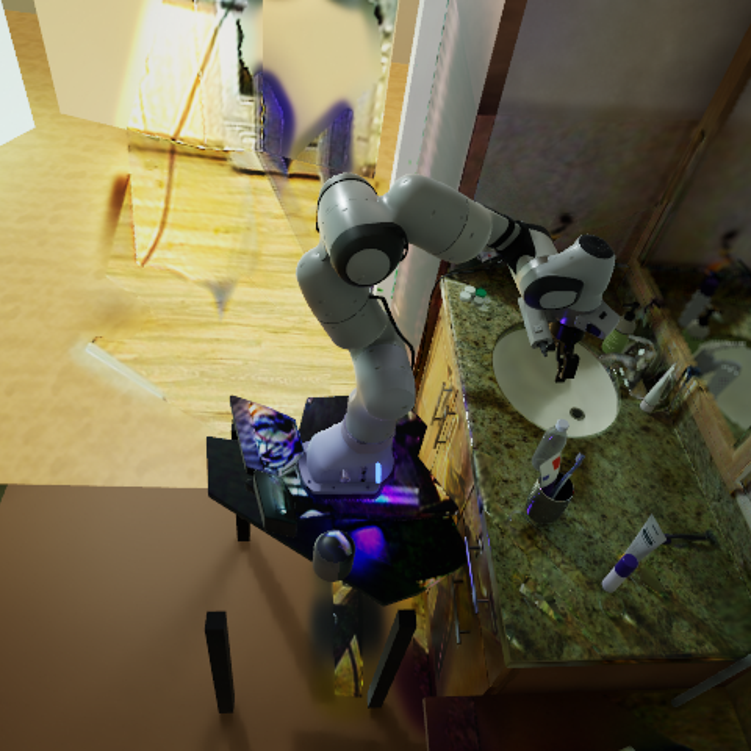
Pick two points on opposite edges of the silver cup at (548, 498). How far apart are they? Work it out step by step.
Actual size ≈ 8.2 cm
Edge pixels: (530, 489), (566, 507)
Size in pixels = √((566 - 530)² + (507 - 489)²) = 40 px
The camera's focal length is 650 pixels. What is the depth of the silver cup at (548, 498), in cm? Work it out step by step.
Depth = focal length · actual size / size in pixels = 650 · 8.2 / 40 = 133.2 cm
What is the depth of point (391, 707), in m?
1.900
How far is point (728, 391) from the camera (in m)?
1.520
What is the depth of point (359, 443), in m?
1.393
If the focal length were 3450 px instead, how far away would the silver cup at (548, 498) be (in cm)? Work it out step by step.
Depth = focal length · actual size / size in pixels = 3450 · 8.2 / 40 = 707.2 cm
